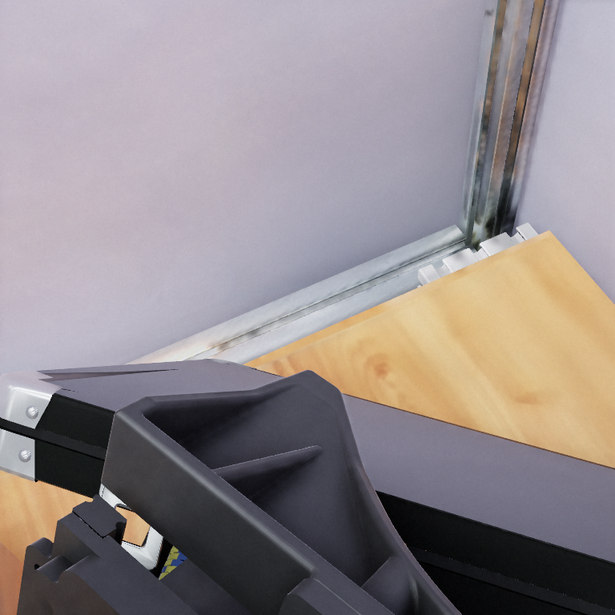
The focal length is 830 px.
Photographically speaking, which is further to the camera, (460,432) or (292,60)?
(292,60)

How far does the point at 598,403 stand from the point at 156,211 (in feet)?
0.933

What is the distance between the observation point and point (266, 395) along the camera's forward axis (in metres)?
0.215

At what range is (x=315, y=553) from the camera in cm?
14.9

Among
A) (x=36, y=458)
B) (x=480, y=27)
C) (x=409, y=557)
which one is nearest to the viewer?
(x=409, y=557)

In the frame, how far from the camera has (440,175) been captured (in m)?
0.591

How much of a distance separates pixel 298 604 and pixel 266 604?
17mm

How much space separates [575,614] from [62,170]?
0.337 metres

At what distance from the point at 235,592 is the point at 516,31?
0.392 m

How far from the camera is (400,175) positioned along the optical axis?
1.875ft

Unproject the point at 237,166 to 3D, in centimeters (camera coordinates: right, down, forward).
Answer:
(-4.2, -8.4, 49.7)

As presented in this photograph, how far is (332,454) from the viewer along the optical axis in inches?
8.05

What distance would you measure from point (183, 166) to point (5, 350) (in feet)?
0.551

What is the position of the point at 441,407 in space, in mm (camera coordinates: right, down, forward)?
(80, 60, 496)

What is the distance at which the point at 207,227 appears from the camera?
0.524 meters

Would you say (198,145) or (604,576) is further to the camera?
(198,145)

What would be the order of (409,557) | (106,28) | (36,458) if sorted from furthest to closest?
(106,28)
(36,458)
(409,557)

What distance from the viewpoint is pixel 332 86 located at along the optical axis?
48.2 centimetres

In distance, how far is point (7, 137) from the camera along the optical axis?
1.352 ft

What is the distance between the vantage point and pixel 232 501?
155 millimetres

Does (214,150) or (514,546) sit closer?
(514,546)

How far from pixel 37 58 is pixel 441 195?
31.7 centimetres

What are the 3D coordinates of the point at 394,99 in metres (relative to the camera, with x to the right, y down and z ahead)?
(0.053, -0.128, 0.513)
